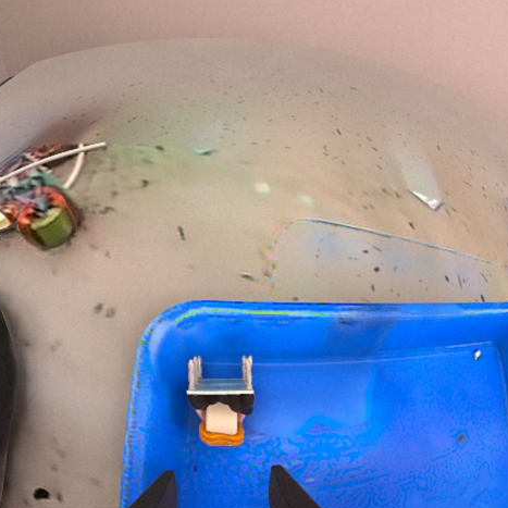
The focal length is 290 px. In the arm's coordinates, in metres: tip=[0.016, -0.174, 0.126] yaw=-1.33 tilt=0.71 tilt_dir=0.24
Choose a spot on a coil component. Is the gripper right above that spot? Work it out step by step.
Coil component: pixel (224, 412)
Spot straight below the gripper: (223, 468)
Gap right in the image: about 0.001 m
Gap up in the image: about 0.024 m
Image right, in the arm's axes = (cos(yaw), sin(yaw)) = (cos(-1.33), sin(-1.33)) = (0.238, -0.971)
Image up, in the arm's axes = (-sin(yaw), cos(yaw)) = (0.971, 0.238)
Move = gap right * image right + gap up * image up = 0.001 * (0.238, -0.971) + 0.024 * (0.971, 0.238) = (0.024, 0.005) m
New position = tip + move = (0.016, -0.174) + (0.024, 0.005) = (0.040, -0.169) m
Length of the move = sqrt(0.024^2 + 0.005^2) = 0.025 m
Lined up (within 0.02 m)? 0.025 >= 0.02, so no
